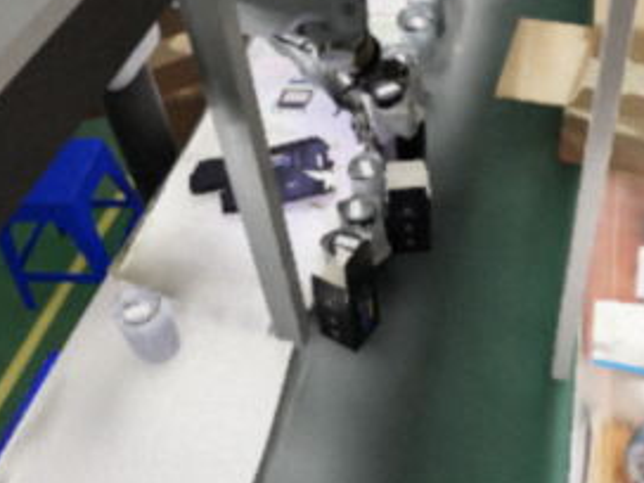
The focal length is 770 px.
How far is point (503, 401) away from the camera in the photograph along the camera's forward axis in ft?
4.044

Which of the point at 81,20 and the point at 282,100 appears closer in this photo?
the point at 81,20

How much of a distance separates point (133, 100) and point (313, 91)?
426 mm

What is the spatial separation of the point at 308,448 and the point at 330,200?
540 millimetres

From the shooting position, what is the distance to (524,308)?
4.422 ft

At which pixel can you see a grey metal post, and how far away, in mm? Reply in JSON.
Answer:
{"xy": [214, 39], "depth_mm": 891}

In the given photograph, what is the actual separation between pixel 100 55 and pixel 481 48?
1265mm

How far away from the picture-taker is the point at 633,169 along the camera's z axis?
4.923 feet

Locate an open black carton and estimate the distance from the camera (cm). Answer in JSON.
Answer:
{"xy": [406, 204], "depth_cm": 137.3}

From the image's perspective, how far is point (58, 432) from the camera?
1276 mm

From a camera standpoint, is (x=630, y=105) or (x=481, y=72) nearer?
(x=630, y=105)

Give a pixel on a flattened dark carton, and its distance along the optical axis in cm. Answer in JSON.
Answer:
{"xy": [297, 176], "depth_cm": 158.0}

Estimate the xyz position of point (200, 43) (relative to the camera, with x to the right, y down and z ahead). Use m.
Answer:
(-0.144, -0.235, 0.902)

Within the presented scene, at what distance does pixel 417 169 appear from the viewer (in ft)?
4.629

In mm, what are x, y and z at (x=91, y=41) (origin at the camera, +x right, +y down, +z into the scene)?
(-246, -214, 811)

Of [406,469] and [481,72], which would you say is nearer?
[406,469]

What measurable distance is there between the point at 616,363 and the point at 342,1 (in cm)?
70.3

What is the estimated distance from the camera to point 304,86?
1.844m

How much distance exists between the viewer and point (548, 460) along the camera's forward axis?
115.7cm

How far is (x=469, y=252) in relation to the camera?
4.762 ft
